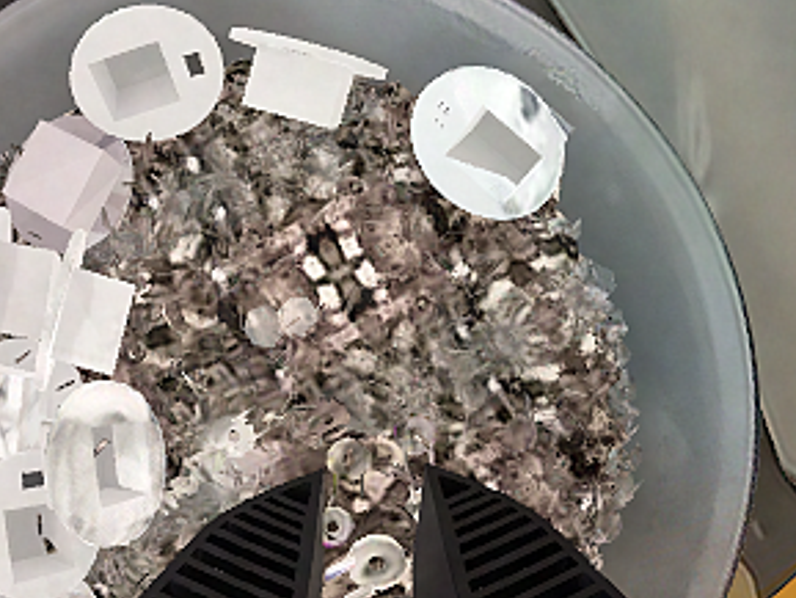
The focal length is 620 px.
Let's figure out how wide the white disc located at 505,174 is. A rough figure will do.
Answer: 4 centimeters
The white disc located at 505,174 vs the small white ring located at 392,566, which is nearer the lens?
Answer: The small white ring
